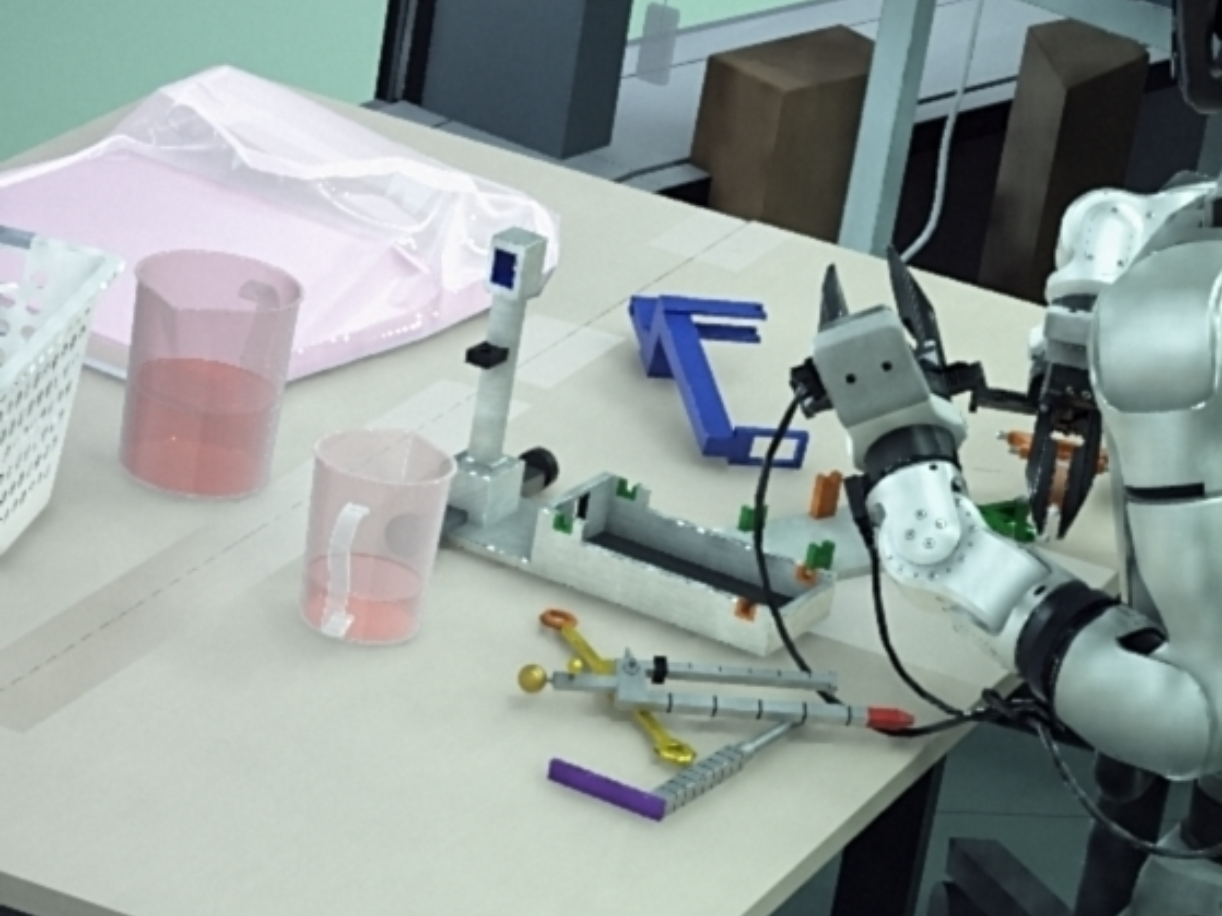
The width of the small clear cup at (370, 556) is 0.2ft.
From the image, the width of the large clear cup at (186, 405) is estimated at 0.3ft.
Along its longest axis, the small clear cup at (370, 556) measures 0.4ft.
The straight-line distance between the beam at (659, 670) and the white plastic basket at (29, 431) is 1.2ft.
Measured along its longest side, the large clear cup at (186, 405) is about 0.5ft.
